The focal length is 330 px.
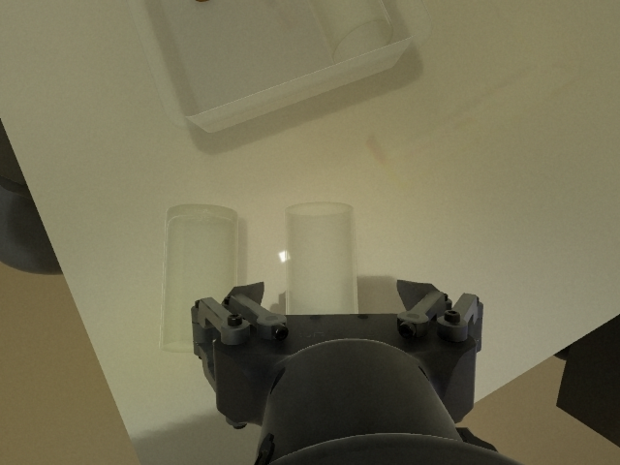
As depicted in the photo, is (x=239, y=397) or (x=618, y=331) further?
(x=618, y=331)

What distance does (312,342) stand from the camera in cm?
11.6

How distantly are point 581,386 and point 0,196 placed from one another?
1.302 meters

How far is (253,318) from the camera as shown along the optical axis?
130 millimetres

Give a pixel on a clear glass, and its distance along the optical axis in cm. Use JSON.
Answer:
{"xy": [333, 270], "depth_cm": 26.3}

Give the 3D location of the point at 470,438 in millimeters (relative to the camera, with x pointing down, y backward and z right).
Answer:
(40, -65, 31)

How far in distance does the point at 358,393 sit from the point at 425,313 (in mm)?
69

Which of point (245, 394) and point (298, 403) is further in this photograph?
point (245, 394)

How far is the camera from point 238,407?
10.8cm

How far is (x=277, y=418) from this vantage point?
0.236 ft

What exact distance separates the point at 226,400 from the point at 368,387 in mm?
65

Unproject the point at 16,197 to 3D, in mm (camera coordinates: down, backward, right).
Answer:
(-84, -788, -696)

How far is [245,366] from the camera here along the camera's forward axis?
0.105 m

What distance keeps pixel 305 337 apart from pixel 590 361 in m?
0.728

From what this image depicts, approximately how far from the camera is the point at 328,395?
68 millimetres

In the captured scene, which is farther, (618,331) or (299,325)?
(618,331)

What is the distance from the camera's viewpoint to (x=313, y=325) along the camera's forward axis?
130 millimetres

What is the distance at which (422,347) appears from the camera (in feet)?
0.365
